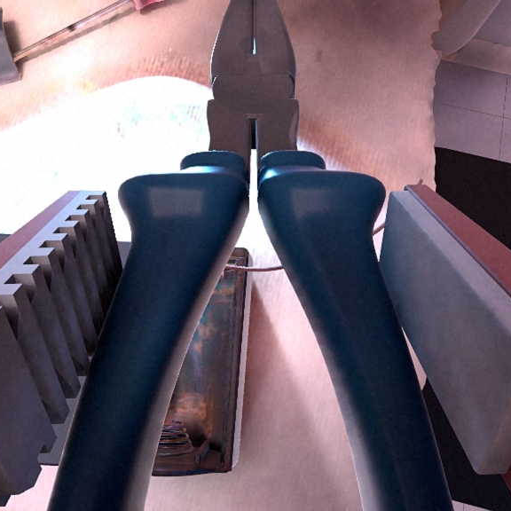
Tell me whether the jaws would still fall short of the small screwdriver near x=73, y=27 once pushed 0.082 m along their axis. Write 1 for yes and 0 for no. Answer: 1
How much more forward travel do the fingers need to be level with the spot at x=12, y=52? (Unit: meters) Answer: 0.161 m
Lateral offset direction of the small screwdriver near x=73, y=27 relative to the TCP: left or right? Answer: left
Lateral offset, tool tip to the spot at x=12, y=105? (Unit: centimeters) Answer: left 11.3 cm
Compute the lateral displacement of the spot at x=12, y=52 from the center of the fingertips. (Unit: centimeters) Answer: left 11.7 cm
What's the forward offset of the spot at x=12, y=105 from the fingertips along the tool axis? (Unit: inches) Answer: 5.5 in
